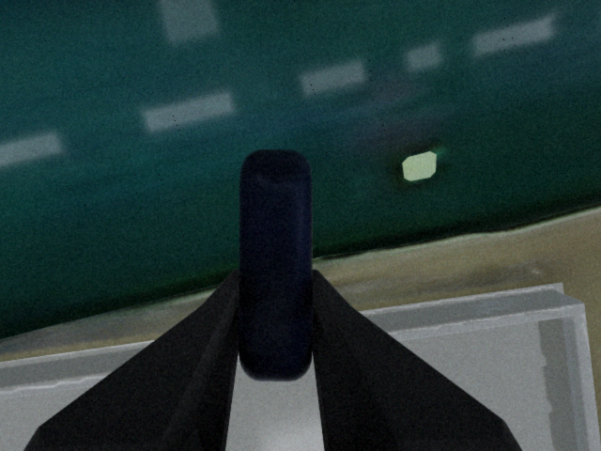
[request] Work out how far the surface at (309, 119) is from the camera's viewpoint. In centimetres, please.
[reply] 20
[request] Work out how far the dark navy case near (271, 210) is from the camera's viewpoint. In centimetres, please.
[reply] 10
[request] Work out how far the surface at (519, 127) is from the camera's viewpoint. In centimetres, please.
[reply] 21
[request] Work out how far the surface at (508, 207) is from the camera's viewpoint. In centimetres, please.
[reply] 21
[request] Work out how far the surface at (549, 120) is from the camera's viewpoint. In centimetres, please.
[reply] 22
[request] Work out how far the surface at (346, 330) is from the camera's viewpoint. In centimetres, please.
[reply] 7
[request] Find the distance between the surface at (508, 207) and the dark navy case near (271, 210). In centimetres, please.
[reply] 20
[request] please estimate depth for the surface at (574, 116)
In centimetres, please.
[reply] 22
